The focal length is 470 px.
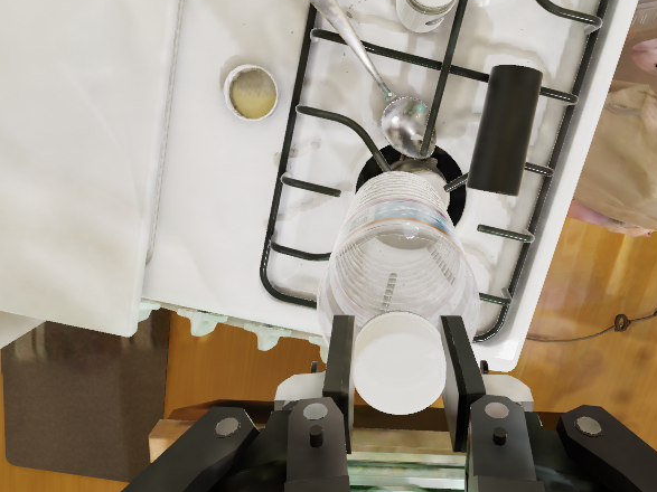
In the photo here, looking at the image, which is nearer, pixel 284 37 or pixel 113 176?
pixel 284 37

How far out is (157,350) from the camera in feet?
5.05

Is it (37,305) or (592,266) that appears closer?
(37,305)

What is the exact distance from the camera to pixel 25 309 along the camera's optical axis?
1.476 ft

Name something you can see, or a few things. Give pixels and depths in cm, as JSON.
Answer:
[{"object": "black cylinder", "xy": [513, 139], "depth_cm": 32.1}, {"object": "plastic water bottle", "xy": [386, 267], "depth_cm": 15.6}]

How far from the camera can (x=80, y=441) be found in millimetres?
1666

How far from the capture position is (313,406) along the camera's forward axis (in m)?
0.11

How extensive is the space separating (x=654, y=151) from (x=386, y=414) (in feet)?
1.50

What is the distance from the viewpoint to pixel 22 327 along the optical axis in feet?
2.47

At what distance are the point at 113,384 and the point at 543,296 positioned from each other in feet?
4.50

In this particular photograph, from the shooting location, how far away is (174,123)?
0.41 metres

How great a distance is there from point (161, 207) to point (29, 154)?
10.8 centimetres

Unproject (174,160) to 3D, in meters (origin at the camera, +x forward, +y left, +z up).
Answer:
(0.416, 0.129, 0.074)

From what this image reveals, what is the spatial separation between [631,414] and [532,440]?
1719mm

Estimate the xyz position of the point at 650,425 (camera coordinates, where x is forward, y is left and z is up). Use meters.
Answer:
(1.457, -1.058, -0.587)

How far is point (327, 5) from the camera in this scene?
333 mm

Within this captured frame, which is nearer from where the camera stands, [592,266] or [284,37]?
[284,37]

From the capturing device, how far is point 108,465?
168.6 centimetres
